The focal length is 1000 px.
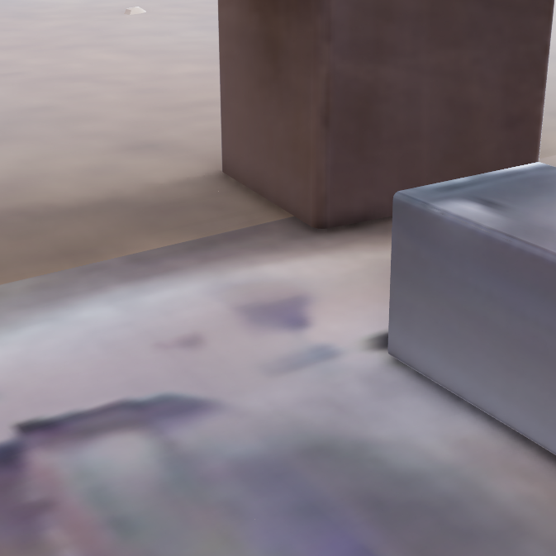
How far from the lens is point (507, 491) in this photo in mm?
184

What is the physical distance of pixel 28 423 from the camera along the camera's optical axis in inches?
8.15

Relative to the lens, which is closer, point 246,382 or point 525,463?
point 525,463

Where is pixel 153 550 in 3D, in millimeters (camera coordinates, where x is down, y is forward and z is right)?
(46, 169, -21)

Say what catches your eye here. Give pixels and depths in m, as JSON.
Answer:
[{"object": "dark brown block", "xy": [449, 37], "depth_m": 0.306}]

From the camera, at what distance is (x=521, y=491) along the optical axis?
0.603 feet

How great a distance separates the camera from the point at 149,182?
35.4cm

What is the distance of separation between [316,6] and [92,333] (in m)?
0.113

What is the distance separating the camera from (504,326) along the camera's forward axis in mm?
194

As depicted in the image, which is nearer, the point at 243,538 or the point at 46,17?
the point at 243,538

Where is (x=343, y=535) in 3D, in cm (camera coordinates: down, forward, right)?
(4.4, 17.3, 1.1)

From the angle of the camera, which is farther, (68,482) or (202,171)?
(202,171)

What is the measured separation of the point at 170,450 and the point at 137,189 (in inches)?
6.50

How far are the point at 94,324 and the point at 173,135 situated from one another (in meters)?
0.177

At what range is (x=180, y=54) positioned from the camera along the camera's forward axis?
574mm

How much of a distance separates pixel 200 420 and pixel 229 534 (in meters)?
0.038

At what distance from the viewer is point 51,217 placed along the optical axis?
32.1 centimetres

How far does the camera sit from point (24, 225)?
31.4cm
